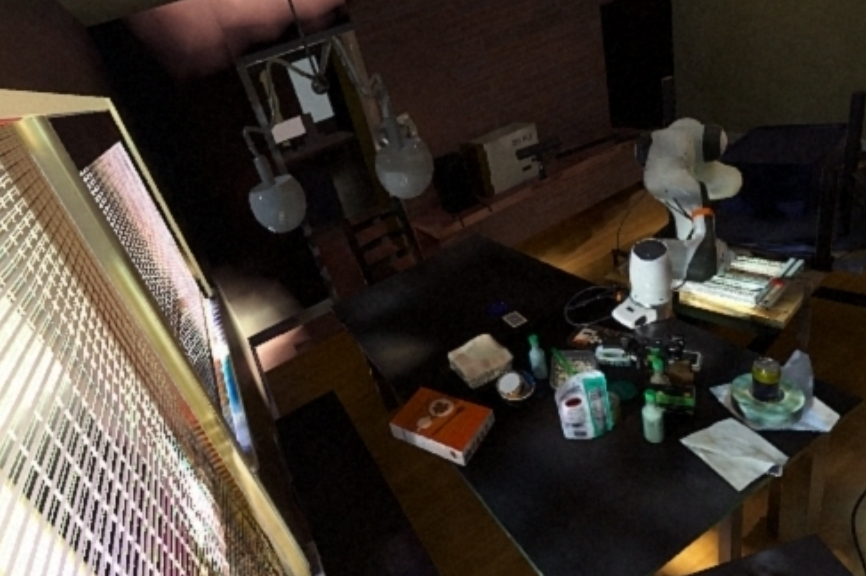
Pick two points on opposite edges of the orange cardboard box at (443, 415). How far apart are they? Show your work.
Physical size: about 20.2 cm
Endpoints: (429, 451), (452, 396)
Apparent size = sqrt((452 - 429)^2 + (451 - 396)^2) = 60 px
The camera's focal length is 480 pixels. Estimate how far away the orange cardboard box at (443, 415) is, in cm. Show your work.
Distance from the camera = focal length * physical size / apparent size = 480 * 20.2 / 60 = 161.6 cm
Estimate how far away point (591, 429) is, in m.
1.354
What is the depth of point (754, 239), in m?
1.812
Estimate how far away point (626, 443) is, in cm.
131.9
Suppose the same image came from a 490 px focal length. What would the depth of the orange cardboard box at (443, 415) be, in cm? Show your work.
Distance from the camera = focal length * physical size / apparent size = 490 * 20.2 / 60 = 165.0 cm
